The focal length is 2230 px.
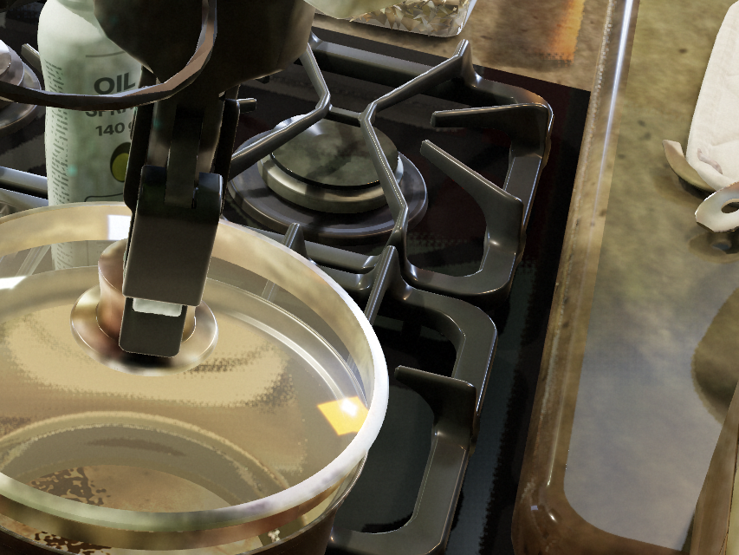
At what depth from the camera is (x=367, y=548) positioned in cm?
99.1

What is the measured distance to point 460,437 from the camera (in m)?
1.06

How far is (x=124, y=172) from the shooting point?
1056mm

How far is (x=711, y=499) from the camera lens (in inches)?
30.84

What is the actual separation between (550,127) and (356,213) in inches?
5.57

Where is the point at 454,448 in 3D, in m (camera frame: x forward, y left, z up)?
(1.056, -0.040, -0.081)

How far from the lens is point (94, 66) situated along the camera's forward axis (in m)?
1.02

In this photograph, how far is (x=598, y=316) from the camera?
92.0 cm

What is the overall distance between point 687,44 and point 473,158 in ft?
0.74

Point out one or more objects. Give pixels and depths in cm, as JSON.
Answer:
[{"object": "stove grate", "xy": [525, 130], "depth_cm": 127.9}]

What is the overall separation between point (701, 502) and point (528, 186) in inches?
18.03

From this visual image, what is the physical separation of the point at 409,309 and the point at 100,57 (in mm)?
226

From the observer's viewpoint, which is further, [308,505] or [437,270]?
[437,270]

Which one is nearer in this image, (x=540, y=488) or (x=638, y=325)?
(x=540, y=488)

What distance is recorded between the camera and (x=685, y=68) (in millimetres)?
1104

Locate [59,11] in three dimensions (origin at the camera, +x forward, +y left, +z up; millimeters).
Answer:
(1017, 141, 121)

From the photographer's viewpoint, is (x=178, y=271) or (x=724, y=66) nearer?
(x=178, y=271)

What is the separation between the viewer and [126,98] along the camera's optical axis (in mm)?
639
